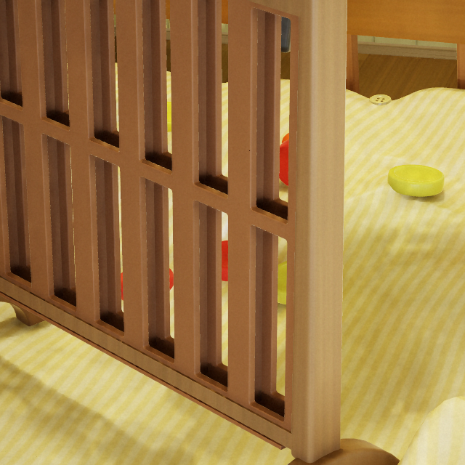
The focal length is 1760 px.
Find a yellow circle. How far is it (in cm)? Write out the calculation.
Position in the image: (432, 184)
Edge pixels: (388, 177), (443, 183)
Size in pixels = sqrt((443 - 388)^2 + (183 - 177)^2) = 55 px
Actual size ≈ 3.2 cm
Depth = focal length * actual size / size in pixels = 1760 * 3.2 / 55 = 102.4 cm
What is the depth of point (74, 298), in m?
0.84
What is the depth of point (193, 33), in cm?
70.3
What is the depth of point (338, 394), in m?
0.72
